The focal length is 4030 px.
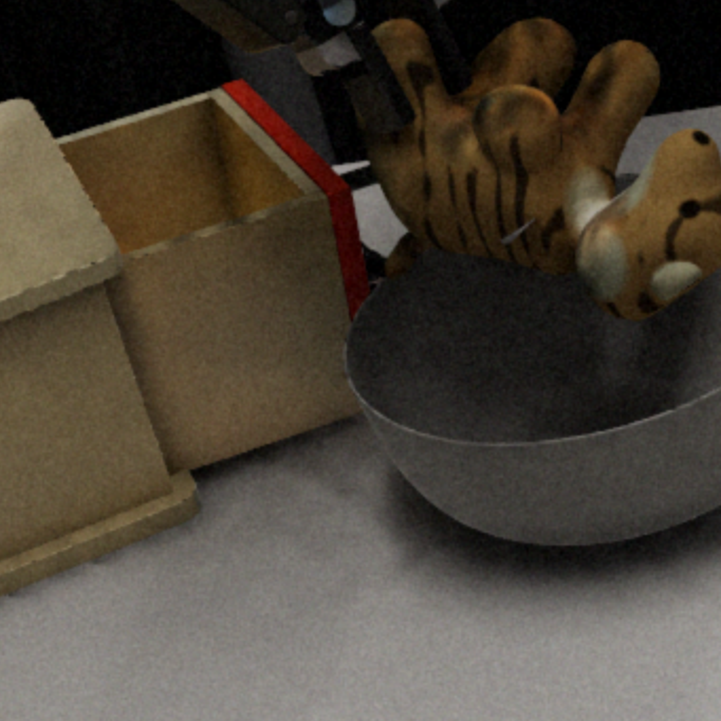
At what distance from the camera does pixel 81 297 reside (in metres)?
1.394

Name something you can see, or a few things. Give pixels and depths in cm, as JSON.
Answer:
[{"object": "light wooden box", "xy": [45, 411], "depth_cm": 140.9}, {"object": "brown striped toy tiger", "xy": [533, 182], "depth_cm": 130.8}]

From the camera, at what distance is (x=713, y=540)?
1.343 metres

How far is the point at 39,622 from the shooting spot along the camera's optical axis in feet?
4.618

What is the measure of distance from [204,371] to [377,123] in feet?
0.485

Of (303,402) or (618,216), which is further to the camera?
(303,402)

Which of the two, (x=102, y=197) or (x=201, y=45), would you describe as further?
(x=201, y=45)

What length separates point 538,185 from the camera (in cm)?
130.8

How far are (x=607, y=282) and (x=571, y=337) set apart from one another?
0.516ft

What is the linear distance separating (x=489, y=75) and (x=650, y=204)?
0.342 feet

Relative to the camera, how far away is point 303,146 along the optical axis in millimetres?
1463

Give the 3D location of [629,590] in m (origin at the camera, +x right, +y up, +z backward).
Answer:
(0.089, -0.076, -1.330)

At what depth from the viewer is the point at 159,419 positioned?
1438 mm

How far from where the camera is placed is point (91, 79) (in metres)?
2.889

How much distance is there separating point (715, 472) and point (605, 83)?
0.136 metres

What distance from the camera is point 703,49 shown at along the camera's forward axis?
1632 mm

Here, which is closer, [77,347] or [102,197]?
[77,347]

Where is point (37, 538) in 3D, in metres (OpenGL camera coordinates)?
(-0.115, -0.063, -1.430)
